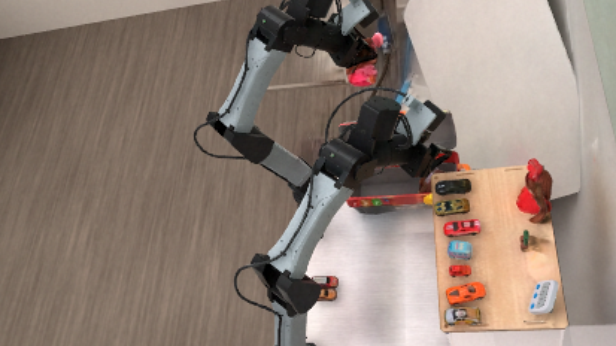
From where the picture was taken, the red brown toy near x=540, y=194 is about 1.2 meters away.
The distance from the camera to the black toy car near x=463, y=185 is 1.3 meters.
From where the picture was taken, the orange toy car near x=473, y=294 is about 1.2 meters away.
